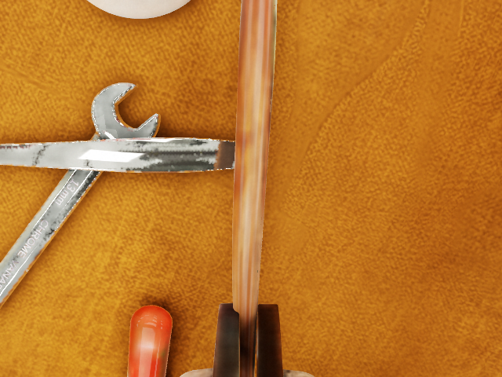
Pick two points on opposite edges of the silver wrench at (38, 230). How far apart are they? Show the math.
True size ~ 1.2 cm
Edges: (29, 223), (51, 240)
Size in pixels = sqrt((51 - 29)**2 + (240 - 223)**2) = 28 px
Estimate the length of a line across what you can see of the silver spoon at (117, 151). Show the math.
True size ~ 1.3 cm
Edges: (117, 139), (117, 172)
Size in pixels = 172 - 139 = 33 px
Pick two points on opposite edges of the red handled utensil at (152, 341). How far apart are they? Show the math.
True size ~ 1.7 cm
Edges: (129, 340), (170, 342)
Size in pixels = sqrt((170 - 129)**2 + (342 - 340)**2) = 41 px
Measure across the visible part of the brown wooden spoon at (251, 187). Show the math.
True size ~ 1.1 cm
Edges: (233, 187), (265, 188)
Size in pixels = sqrt((265 - 233)**2 + (188 - 187)**2) = 32 px
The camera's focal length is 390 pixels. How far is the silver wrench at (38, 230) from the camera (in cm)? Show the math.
Distance from the camera = focal length * true size / size in pixels = 390 * 1.2 / 28 = 16.7 cm
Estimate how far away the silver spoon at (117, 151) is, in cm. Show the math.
Distance from the camera = focal length * true size / size in pixels = 390 * 1.3 / 33 = 15.4 cm
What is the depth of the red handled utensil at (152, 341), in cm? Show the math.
Distance from the camera = focal length * true size / size in pixels = 390 * 1.7 / 41 = 16.2 cm
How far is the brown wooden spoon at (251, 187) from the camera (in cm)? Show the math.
Distance from the camera = focal length * true size / size in pixels = 390 * 1.1 / 32 = 13.4 cm
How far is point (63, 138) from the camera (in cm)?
16.8
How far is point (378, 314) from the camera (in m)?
0.173
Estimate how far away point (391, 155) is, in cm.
16.4
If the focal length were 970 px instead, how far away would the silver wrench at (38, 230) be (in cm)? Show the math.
Distance from the camera = focal length * true size / size in pixels = 970 * 1.2 / 28 = 41.6 cm
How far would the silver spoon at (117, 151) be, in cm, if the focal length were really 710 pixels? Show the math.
Distance from the camera = focal length * true size / size in pixels = 710 * 1.3 / 33 = 28.0 cm
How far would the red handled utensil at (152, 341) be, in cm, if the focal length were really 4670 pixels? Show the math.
Distance from the camera = focal length * true size / size in pixels = 4670 * 1.7 / 41 = 193.6 cm
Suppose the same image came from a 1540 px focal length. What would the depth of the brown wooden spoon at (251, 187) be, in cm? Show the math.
Distance from the camera = focal length * true size / size in pixels = 1540 * 1.1 / 32 = 52.9 cm
